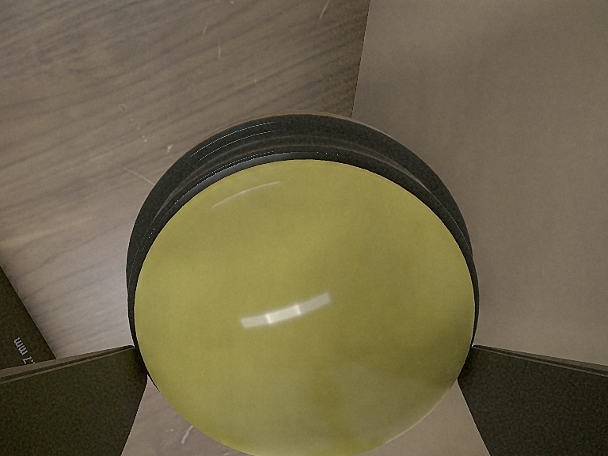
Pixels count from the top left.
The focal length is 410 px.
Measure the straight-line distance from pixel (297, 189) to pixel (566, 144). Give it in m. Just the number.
0.102
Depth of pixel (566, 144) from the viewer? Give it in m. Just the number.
0.131
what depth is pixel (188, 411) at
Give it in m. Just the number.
0.086
